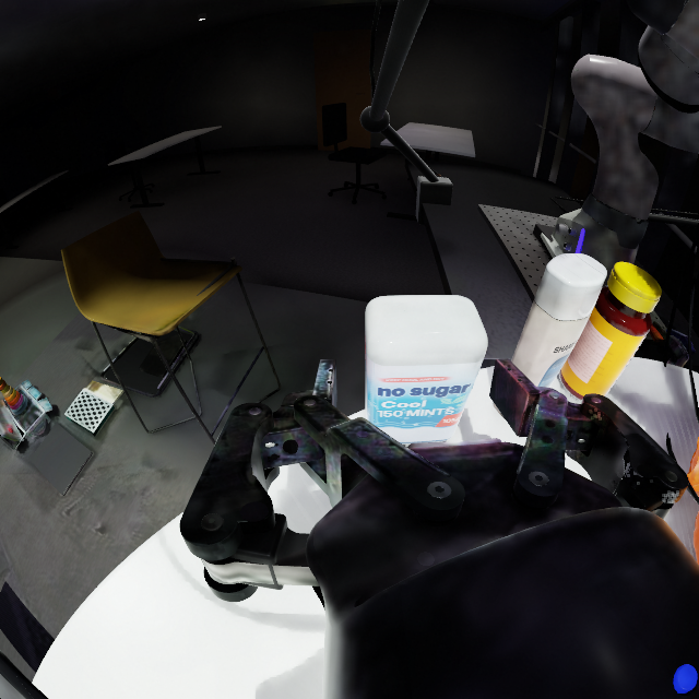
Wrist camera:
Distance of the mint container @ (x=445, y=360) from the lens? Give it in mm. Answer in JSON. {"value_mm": 152}
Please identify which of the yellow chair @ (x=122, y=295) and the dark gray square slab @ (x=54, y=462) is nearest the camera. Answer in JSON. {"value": "yellow chair"}
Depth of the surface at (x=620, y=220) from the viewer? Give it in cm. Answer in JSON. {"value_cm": 39.1}
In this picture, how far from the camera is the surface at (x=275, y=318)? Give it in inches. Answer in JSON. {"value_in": 77.0}
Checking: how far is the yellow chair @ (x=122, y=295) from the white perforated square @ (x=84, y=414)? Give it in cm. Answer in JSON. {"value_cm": 94.3}
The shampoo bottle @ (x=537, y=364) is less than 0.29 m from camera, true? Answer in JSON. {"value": true}
